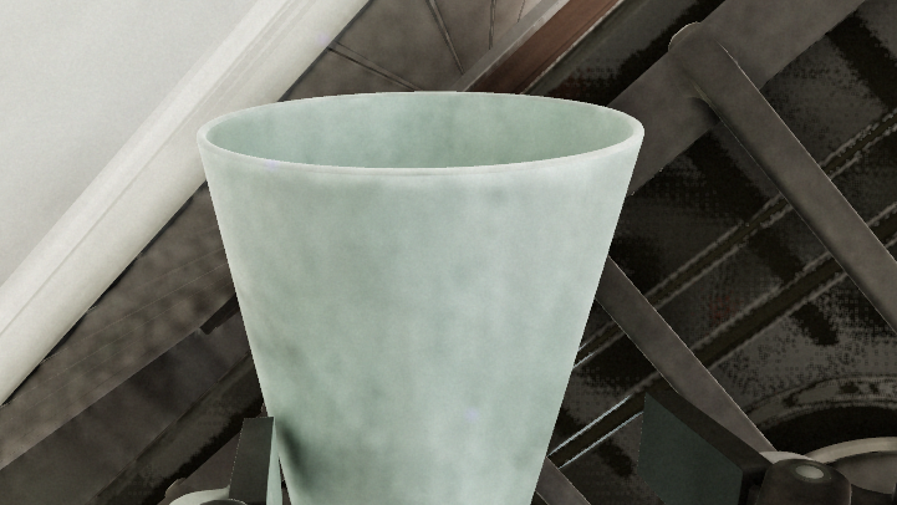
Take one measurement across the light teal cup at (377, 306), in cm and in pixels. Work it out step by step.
Real size: about 7.3 cm
Edges: (227, 260), (573, 366)
Size in pixels = sqrt((573 - 227)^2 + (366 - 260)^2) = 362 px
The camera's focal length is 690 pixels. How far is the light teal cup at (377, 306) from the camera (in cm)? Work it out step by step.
Depth = focal length * real size / size in pixels = 690 * 7.3 / 362 = 13.9 cm
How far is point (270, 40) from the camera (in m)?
0.204
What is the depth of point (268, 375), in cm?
14.8
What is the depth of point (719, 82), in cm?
17.0
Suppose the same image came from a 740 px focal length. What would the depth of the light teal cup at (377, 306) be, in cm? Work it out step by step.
Depth = focal length * real size / size in pixels = 740 * 7.3 / 362 = 14.9 cm
